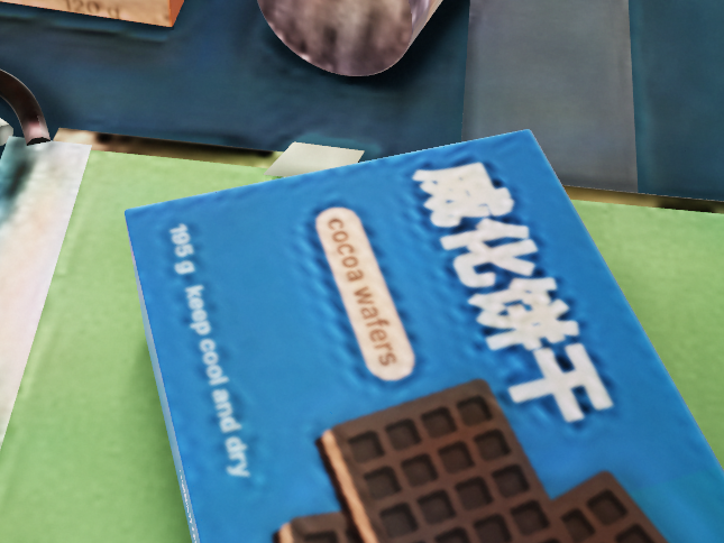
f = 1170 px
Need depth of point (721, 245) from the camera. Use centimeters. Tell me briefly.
From where the picture was taken, point (721, 245) is about 31.0 centimetres away.
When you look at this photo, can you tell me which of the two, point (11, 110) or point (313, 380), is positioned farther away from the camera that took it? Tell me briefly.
Comparing point (11, 110) with point (313, 380), the object at greater depth is point (11, 110).
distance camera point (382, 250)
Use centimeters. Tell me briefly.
Seen from the camera, point (382, 250) lies at a depth of 24.5 centimetres.
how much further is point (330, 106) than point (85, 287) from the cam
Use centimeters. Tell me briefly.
The distance from the camera to point (330, 106) exceeds that to point (85, 287) by 5.1 centimetres.
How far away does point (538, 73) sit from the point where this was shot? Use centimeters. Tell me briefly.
The distance from the camera to point (538, 73) is 35.6 centimetres.
